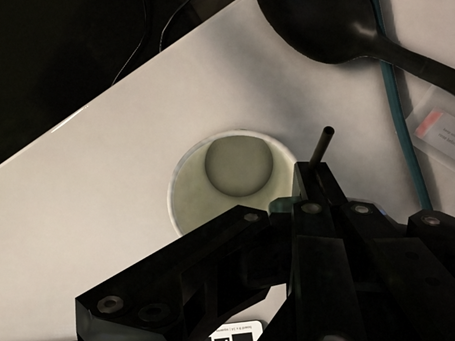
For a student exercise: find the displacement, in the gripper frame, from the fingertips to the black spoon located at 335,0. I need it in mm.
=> 49 mm right, 64 mm up, 202 mm forward
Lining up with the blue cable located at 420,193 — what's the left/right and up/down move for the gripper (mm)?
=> 130 mm right, 85 mm down
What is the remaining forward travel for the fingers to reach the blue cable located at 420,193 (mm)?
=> 171 mm
